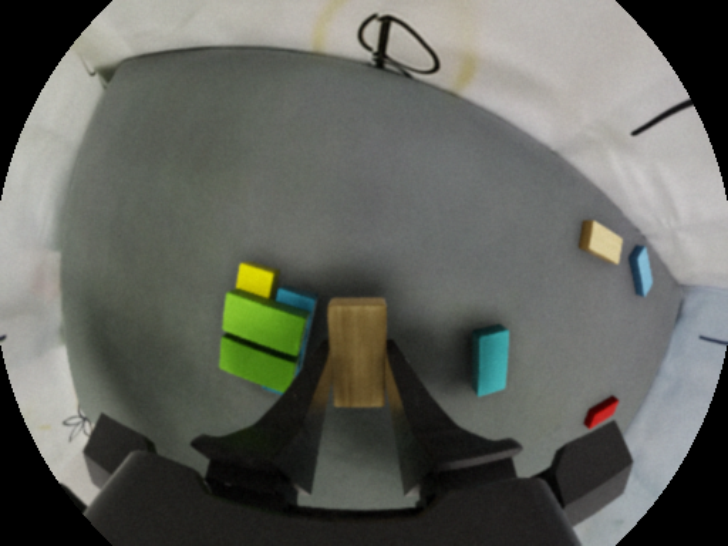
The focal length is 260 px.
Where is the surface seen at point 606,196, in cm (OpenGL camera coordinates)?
(24.0, 7.5, -16.3)

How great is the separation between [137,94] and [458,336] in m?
0.402

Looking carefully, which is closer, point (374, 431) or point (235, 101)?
point (235, 101)

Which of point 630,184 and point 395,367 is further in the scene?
point 630,184

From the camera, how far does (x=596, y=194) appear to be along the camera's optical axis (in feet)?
0.540

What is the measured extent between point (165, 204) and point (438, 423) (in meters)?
0.243

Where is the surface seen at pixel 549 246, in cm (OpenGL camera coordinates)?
(15.4, 2.2, -17.3)

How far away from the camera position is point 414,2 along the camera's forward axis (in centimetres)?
8.8

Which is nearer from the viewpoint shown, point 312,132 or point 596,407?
point 312,132

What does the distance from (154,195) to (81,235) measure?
0.158m

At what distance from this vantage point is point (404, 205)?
169 mm

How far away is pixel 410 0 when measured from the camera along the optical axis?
0.288 ft

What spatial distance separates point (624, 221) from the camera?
0.168m

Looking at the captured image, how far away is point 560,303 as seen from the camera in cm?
18.0

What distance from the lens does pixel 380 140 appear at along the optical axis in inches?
6.39

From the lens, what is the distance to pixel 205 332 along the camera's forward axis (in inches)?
7.25

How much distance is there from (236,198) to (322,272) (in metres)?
0.086
